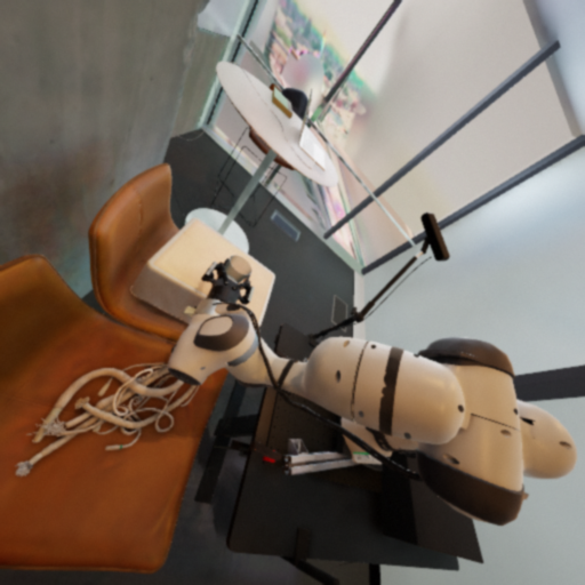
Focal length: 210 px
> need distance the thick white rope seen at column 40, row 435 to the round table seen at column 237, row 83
As the crow flies, the thick white rope seen at column 40, row 435 to the round table seen at column 237, row 83 is 1.529 m.
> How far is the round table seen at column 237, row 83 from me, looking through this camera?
The estimated depth of the round table seen at column 237, row 83 from the camera is 1.098 m.
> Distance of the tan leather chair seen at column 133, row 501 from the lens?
Looking through the camera, the tan leather chair seen at column 133, row 501 is about 0.468 m away.
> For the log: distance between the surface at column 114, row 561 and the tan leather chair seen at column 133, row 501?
A straight line from the surface at column 114, row 561 to the tan leather chair seen at column 133, row 501 would be 0.083 m long.
